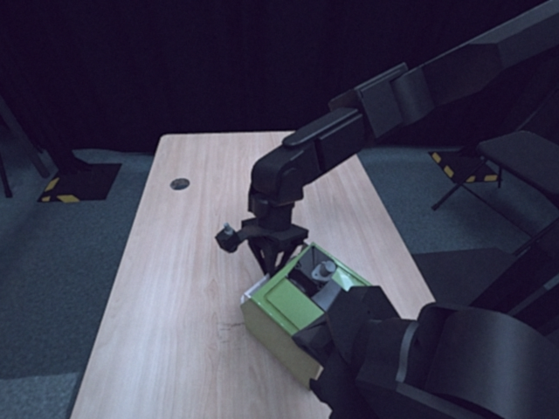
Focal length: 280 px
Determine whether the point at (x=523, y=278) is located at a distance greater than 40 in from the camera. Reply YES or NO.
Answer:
NO.
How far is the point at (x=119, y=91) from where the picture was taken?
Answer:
64.9 in.
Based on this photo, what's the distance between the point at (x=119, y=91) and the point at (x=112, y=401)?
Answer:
67.1 in.
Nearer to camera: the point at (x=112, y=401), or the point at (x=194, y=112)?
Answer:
The point at (x=112, y=401).
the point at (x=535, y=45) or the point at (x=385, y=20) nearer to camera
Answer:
The point at (x=535, y=45).
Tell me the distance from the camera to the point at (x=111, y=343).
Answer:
18.3 in.
